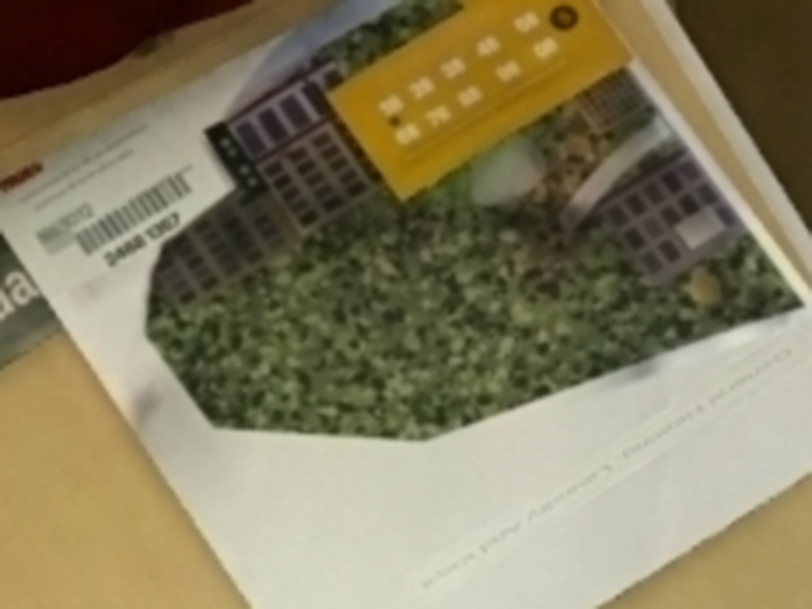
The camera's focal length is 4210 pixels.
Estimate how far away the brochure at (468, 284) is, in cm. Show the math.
Actual size ≈ 22.6 cm
Endpoints: (168, 485), (696, 133)
Size in the image = √((696 − 168)² + (485 − 133)²) = 635 px
Depth = focal length × actual size ÷ size in the image = 4210 × 22.6 ÷ 635 = 149.8 cm
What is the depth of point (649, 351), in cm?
147.1
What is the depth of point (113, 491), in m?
1.473
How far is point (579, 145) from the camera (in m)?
1.499
